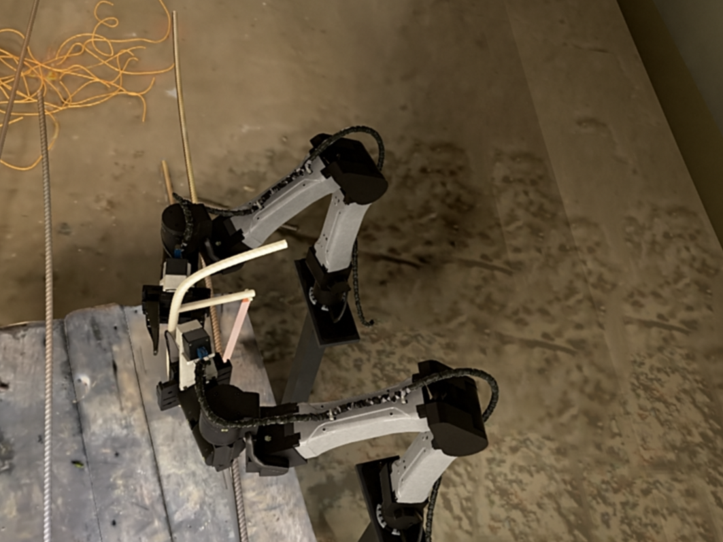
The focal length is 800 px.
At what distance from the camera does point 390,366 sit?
2.179 m

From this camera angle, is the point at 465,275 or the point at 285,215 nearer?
the point at 285,215

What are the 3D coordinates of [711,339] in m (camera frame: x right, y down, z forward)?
(1.110, 0.216, 2.500)

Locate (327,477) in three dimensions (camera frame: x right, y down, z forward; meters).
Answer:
(-0.082, 0.504, 1.953)

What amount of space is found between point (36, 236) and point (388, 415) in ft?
4.892

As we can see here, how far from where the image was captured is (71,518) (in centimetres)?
127.9

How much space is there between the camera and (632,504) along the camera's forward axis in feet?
6.867

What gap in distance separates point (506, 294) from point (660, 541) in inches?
31.66

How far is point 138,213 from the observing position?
2.294 meters

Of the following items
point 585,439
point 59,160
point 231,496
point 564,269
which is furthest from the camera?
point 564,269

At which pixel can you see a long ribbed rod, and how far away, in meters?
[182,126], 1.848 meters

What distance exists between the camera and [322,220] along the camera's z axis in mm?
2439

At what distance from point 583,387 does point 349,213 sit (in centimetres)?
120.9

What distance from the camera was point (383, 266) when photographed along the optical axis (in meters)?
2.382

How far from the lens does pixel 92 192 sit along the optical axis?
2296mm

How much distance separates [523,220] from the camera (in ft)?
8.628

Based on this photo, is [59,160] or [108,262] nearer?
[108,262]

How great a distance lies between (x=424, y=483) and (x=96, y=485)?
53.9cm
